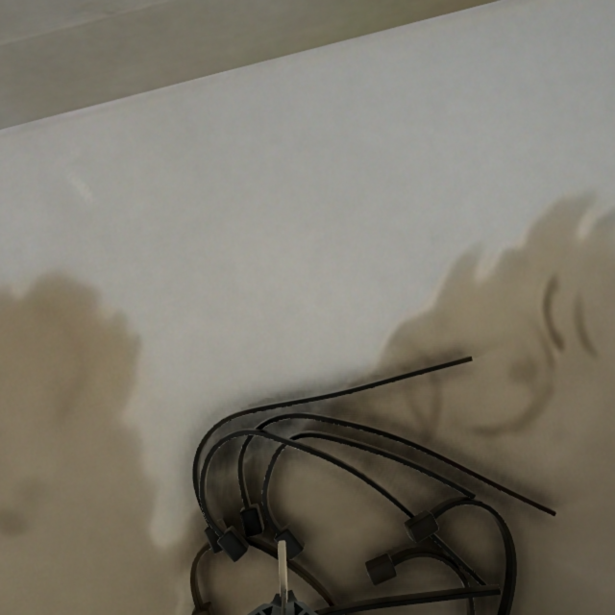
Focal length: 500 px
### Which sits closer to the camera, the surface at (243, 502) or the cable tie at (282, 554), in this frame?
The cable tie at (282, 554)

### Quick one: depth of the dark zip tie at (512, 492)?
193 mm

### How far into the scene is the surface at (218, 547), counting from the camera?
191 mm

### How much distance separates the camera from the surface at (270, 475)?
194 mm

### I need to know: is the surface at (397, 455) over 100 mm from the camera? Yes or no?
Yes

